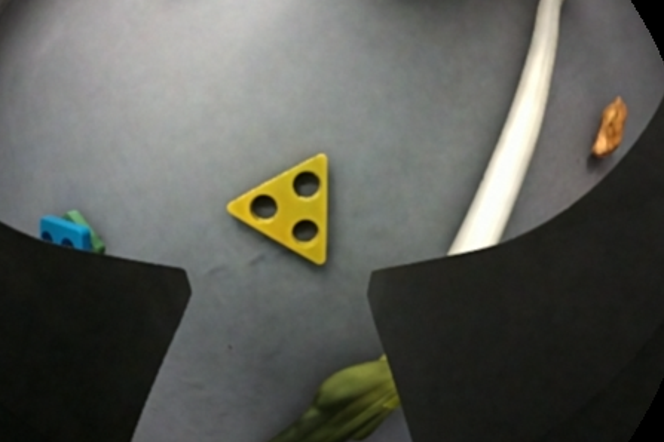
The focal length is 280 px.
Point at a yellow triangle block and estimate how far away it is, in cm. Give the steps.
Position in the image: (293, 214)
Opposite edges: (227, 209), (326, 209)
Apparent size = 326 - 227 = 99 px
Real size: about 4.4 cm
Depth = focal length * real size / apparent size = 280 * 4.4 / 99 = 12.4 cm
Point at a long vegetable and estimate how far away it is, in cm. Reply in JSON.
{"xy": [507, 180], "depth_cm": 10.8}
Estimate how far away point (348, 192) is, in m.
0.129
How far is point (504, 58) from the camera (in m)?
0.114
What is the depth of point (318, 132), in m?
0.124
